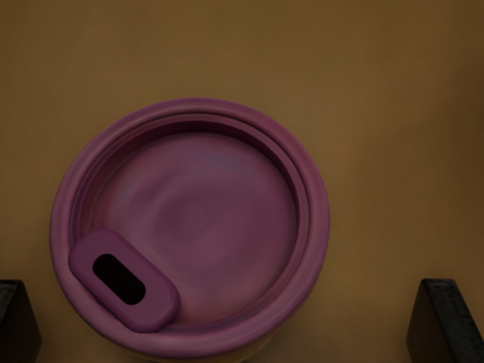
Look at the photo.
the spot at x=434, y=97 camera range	0.171 meters.
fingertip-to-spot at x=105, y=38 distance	0.100 meters.
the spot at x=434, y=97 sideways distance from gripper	Right by 0.065 meters.
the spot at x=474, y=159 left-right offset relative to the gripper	Right by 0.074 meters.
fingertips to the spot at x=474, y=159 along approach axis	0.039 meters.
